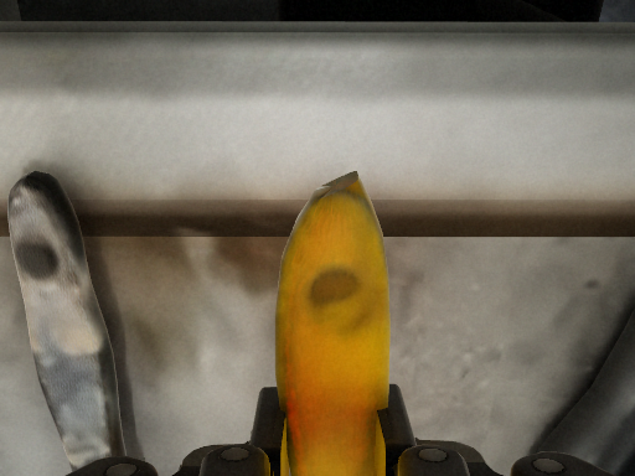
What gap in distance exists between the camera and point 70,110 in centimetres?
15.1

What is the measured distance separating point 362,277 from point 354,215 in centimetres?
1.3

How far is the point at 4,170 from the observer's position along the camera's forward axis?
158 mm

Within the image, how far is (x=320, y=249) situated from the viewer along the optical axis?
122mm

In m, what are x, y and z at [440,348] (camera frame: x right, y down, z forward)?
(0.036, 0.032, 0.190)

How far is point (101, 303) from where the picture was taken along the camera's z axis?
7.19 inches

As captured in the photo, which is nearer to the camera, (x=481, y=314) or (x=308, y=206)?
(x=308, y=206)

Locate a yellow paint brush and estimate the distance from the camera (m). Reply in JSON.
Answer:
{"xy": [328, 278], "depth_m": 0.124}

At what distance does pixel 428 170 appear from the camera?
6.21 inches

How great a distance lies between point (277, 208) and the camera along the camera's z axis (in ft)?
0.54

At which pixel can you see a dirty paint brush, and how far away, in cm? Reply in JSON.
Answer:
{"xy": [70, 306], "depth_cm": 16.4}

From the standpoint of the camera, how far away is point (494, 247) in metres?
0.17

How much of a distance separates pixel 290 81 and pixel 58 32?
52 millimetres

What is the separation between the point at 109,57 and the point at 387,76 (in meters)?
0.06

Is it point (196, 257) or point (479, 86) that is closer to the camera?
point (479, 86)

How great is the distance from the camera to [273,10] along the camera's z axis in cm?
100.0

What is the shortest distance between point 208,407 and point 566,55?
139 millimetres

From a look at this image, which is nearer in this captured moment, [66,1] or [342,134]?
[342,134]

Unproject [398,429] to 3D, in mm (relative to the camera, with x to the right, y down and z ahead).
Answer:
(16, 38, 129)
